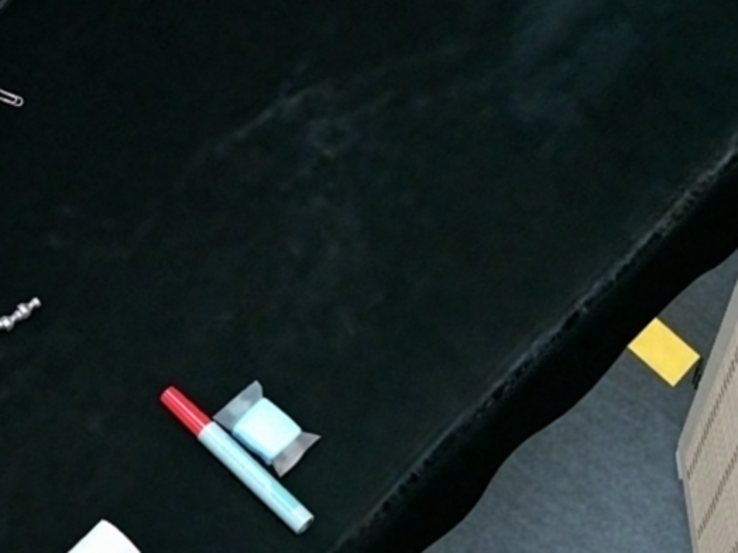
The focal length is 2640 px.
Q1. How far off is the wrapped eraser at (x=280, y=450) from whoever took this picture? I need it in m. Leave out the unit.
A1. 1.92

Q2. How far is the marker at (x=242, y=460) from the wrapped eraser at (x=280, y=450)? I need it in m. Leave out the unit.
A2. 0.03

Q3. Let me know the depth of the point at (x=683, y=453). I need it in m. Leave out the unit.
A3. 2.65

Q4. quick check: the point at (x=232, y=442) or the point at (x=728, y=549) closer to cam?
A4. point at (x=232, y=442)

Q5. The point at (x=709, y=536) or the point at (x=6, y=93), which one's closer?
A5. point at (x=6, y=93)

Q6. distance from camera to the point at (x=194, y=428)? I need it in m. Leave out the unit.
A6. 1.93

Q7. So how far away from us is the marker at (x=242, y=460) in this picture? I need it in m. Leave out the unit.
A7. 1.91

